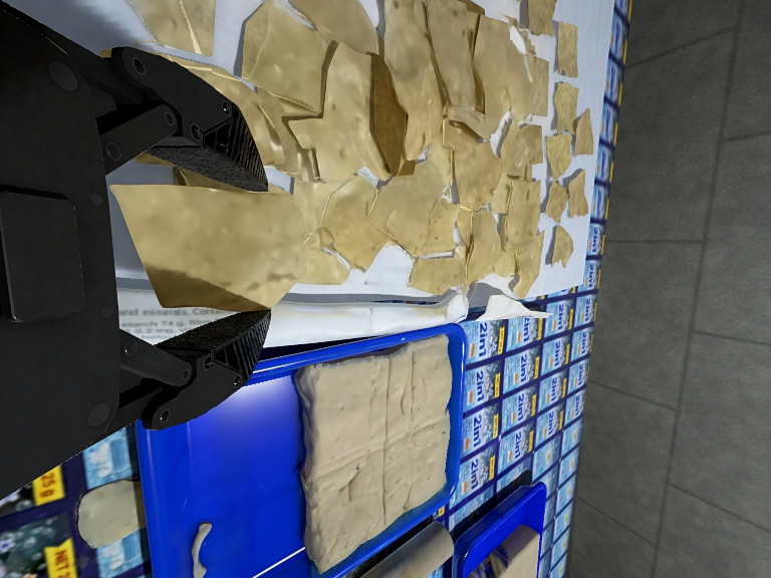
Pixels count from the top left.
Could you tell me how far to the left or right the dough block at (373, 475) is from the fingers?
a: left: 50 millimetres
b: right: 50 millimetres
b
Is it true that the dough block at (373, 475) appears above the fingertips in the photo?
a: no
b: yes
a
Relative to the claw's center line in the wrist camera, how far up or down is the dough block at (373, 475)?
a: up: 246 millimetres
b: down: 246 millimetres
b
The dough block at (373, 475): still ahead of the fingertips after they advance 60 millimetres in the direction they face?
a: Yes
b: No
a
